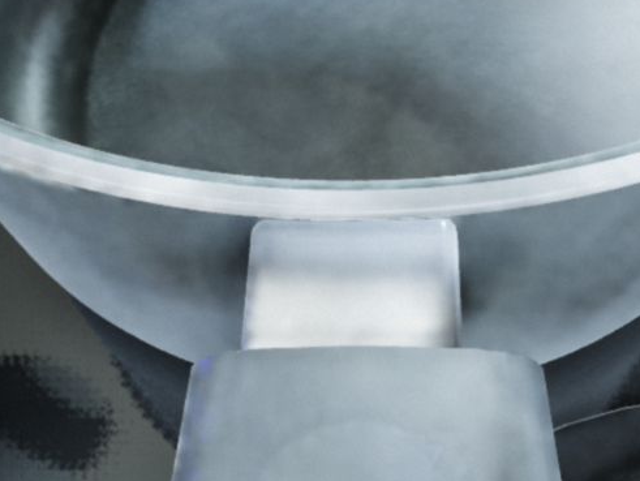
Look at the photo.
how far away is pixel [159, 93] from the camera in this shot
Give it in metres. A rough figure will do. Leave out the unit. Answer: 0.20
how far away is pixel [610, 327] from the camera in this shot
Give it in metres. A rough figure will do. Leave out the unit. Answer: 0.14
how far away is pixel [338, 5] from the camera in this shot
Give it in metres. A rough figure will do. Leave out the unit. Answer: 0.21
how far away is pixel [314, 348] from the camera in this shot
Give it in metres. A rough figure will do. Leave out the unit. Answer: 0.08
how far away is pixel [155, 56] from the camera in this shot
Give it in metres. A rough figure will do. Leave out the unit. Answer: 0.20
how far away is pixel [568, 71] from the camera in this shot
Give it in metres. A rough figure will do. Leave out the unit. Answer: 0.19
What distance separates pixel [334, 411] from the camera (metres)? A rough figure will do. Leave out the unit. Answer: 0.07
